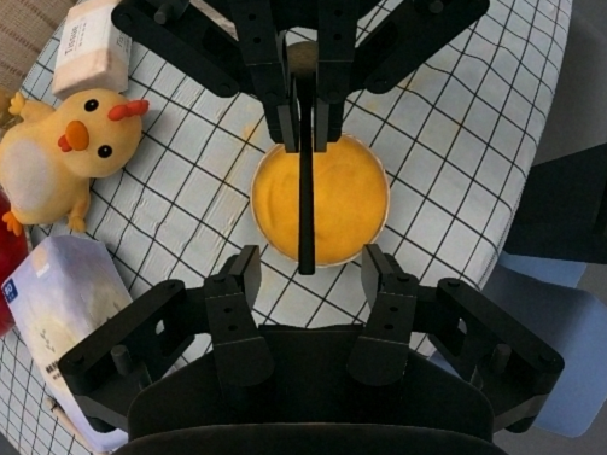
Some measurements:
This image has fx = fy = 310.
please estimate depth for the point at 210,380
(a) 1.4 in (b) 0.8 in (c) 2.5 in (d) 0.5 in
c
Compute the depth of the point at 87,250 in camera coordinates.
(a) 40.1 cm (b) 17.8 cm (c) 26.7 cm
c
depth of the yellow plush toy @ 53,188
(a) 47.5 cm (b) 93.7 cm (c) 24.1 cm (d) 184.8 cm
c
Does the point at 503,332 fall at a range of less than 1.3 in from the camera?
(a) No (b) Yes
a
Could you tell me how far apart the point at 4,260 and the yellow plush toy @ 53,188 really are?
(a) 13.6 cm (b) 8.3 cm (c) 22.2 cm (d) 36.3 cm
a
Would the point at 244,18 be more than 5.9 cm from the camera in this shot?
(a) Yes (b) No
a
